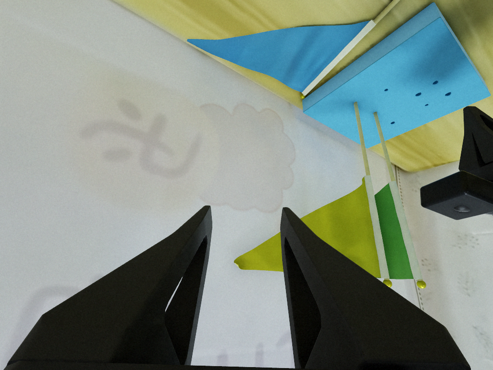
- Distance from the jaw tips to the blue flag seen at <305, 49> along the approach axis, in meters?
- Around 0.283 meters
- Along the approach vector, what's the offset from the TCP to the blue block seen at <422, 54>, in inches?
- Around 9.9 inches
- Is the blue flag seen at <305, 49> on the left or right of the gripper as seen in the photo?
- Right
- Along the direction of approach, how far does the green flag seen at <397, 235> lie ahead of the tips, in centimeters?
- Around 13.1 centimeters
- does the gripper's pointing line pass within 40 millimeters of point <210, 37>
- No
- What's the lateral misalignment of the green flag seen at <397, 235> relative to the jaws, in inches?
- Right 7.8 inches
